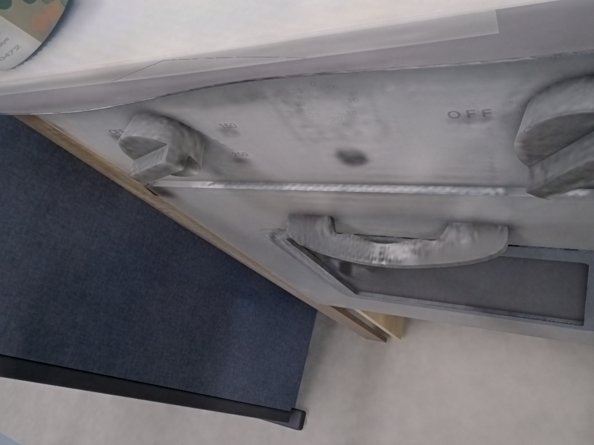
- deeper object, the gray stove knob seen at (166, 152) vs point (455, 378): Point (455, 378).
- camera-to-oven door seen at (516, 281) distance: 0.34 metres.
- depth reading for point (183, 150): 0.24 metres.
